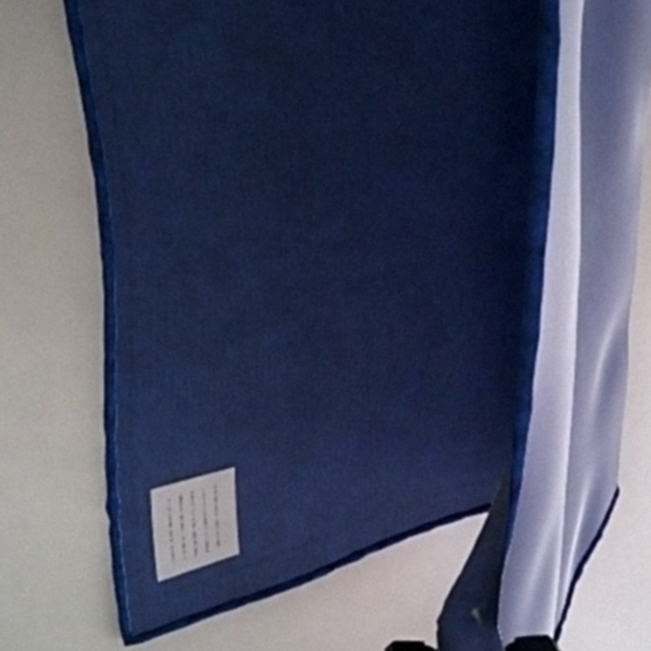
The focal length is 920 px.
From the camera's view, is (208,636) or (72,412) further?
(208,636)

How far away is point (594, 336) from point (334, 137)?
6.8 cm

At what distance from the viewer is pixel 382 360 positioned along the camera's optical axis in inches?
8.32

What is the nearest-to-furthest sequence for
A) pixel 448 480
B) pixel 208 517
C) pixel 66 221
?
pixel 66 221 < pixel 208 517 < pixel 448 480

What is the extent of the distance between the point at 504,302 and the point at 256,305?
0.064 meters

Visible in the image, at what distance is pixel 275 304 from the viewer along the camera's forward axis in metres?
0.196

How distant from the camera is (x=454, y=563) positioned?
240 mm

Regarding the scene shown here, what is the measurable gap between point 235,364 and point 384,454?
47 mm

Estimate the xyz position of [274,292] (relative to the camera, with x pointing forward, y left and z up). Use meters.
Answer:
(0.195, 0.011, 0.007)

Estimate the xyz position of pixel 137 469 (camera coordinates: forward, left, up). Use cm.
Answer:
(19.5, 3.9, -3.0)

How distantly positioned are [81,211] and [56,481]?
5.6cm

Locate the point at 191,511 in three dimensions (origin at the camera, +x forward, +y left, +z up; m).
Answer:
(0.202, 0.029, -0.041)

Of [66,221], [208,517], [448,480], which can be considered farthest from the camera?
[448,480]

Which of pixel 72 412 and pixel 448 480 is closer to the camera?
pixel 72 412

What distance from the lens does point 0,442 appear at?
182 millimetres

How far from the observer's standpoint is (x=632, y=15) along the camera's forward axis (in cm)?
18.1

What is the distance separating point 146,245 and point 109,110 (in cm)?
2.7

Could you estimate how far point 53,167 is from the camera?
0.172 m

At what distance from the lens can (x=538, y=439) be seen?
13.7 cm

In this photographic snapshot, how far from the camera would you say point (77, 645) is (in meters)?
0.201

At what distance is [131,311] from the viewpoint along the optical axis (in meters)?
0.184

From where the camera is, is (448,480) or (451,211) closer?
(451,211)

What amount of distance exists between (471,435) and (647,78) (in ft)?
0.313
